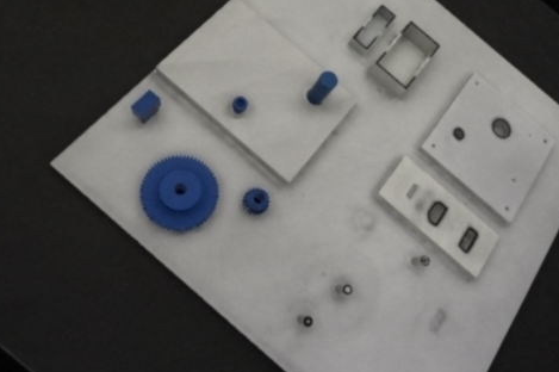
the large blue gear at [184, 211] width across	61mm
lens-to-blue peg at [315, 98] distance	373mm
